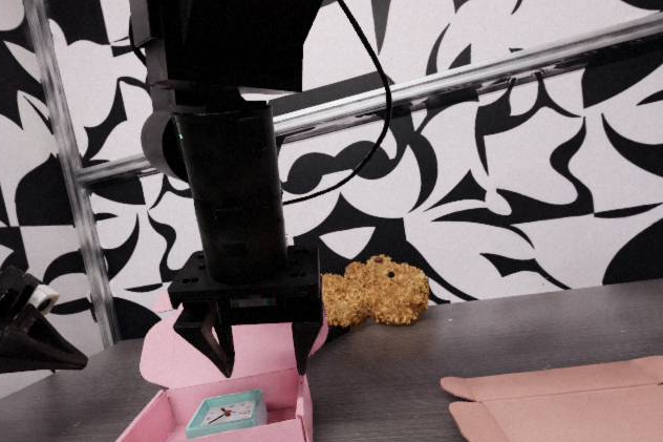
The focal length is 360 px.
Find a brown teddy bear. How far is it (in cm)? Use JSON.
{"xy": [408, 299], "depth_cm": 56.4}
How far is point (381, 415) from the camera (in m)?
0.336
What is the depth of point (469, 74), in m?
0.644
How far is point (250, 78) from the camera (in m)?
0.203
